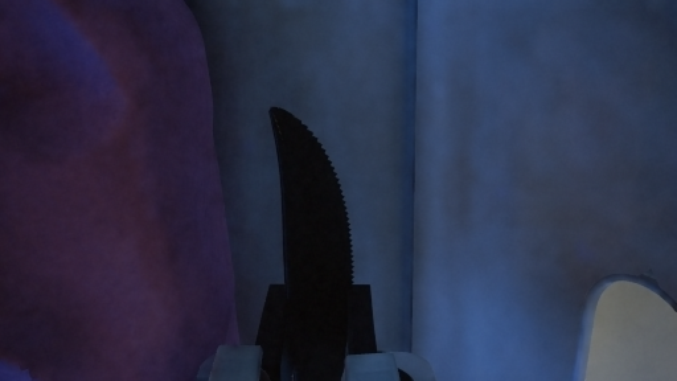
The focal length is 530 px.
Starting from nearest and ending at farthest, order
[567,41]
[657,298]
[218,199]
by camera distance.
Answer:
1. [567,41]
2. [218,199]
3. [657,298]

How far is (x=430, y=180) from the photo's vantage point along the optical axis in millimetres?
192

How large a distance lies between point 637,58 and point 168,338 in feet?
0.419

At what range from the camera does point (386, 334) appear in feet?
0.753

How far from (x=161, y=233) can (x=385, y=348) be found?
0.131 m

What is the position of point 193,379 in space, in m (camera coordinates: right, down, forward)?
(-0.040, 0.052, 0.144)

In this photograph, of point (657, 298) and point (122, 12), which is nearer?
point (122, 12)

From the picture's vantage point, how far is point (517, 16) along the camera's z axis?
0.136 metres

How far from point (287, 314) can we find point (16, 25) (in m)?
0.091

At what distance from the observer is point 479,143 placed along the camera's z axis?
16.0 centimetres

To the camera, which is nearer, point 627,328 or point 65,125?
point 65,125

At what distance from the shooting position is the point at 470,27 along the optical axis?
15.6 cm

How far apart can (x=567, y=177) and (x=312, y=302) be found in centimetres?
7.2

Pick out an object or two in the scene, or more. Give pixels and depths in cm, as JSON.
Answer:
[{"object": "black plastic knife", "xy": [315, 334], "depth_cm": 14.6}]

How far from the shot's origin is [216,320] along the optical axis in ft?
0.495

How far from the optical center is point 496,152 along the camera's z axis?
0.152 m

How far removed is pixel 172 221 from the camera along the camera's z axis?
0.137 meters

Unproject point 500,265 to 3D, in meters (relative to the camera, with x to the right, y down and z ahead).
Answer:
(0.049, 0.023, 0.159)
